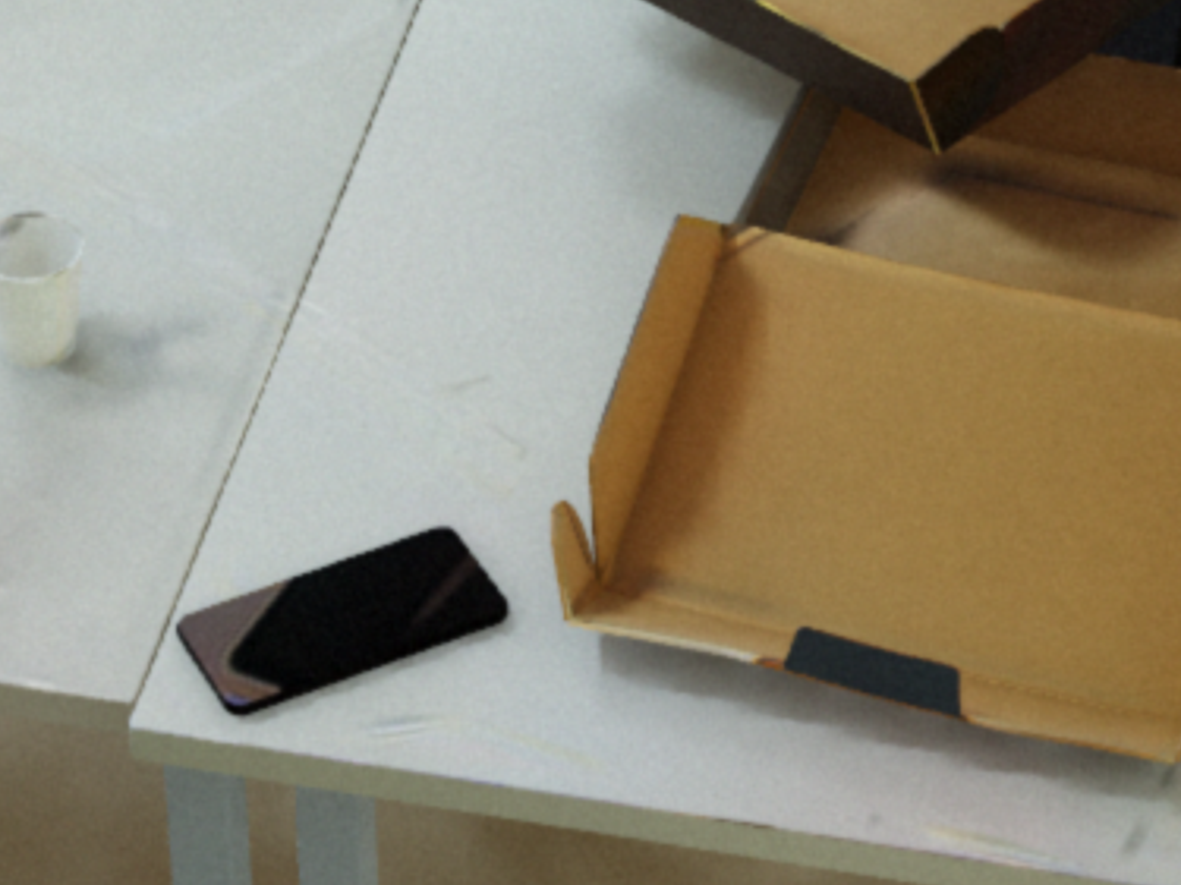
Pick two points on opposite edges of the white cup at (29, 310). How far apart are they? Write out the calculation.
Physical span: about 8.9 cm
Edges: (29, 211), (29, 367)
Span in the image = 367 - 211 = 156 px
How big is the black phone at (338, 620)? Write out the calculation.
Physical span: about 16.4 cm
Edges: (201, 670), (484, 567)
Span in the image = sqrt((484 - 201)^2 + (670 - 567)^2) = 301 px
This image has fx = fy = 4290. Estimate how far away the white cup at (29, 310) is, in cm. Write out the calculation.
Distance from the camera = focal length * physical span / span in the image = 4290 * 8.9 / 156 = 244.8 cm
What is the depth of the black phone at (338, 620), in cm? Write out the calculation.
Distance from the camera = focal length * physical span / span in the image = 4290 * 16.4 / 301 = 233.7 cm
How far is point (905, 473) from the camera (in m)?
2.318
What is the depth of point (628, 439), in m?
2.304
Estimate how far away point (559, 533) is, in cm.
224.1
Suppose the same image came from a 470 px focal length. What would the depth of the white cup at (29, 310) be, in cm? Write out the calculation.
Distance from the camera = focal length * physical span / span in the image = 470 * 8.9 / 156 = 26.8 cm
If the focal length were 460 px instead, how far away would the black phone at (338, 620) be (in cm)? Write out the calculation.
Distance from the camera = focal length * physical span / span in the image = 460 * 16.4 / 301 = 25.1 cm
